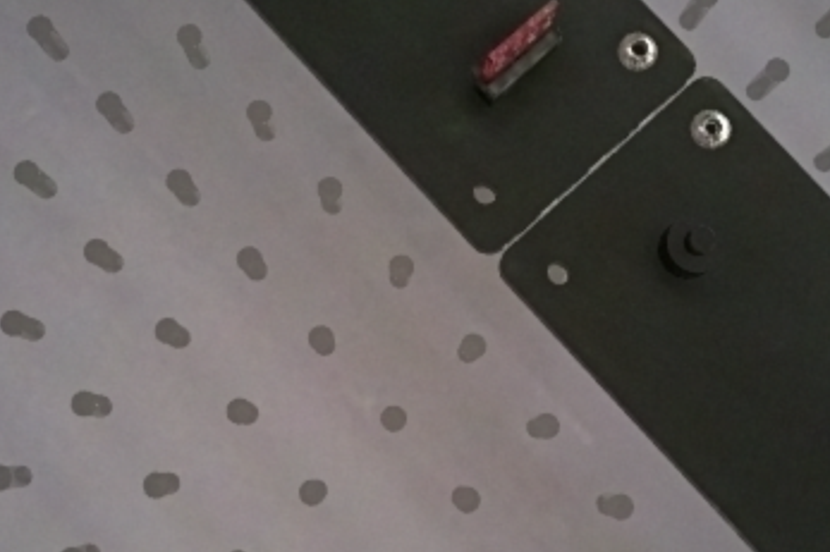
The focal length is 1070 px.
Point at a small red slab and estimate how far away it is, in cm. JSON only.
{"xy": [539, 25], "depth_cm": 23.4}
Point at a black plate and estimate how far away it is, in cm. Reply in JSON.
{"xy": [821, 340], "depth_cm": 24.6}
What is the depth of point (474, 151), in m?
0.248
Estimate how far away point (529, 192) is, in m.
0.247
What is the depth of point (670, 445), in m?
0.242
